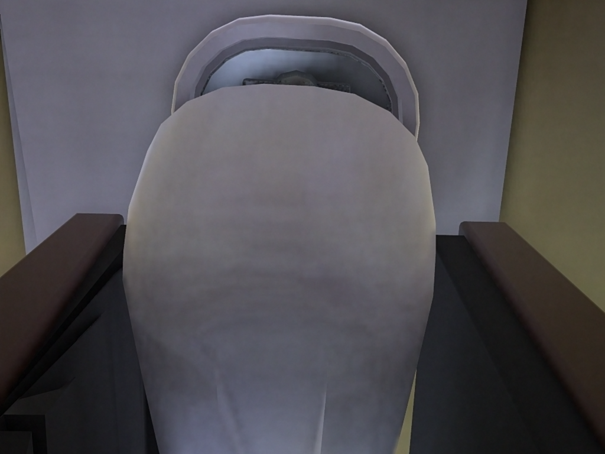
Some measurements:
Q1. Find the depth of the white stapler at (324, 207). In millimetres, please. Number only.
A1. 45

Q2. Find the depth of pixel (370, 317). In millimetres, please. Number only.
A2. 46

Q3. What's the distance to pixel (573, 109) from the camera position (millimetres)? Number only.
A3. 103

Q4. Guess how far pixel (368, 32) is from the lens. In millimetres, please. Number only.
A4. 71

Q5. Taking depth into account, what's the distance between the white stapler at (324, 207) and pixel (573, 109) (millimetres)? Number only.
A5. 71

Q6. How far off is pixel (530, 415) from whoever took this picture (millimetres)? Number only.
A6. 37

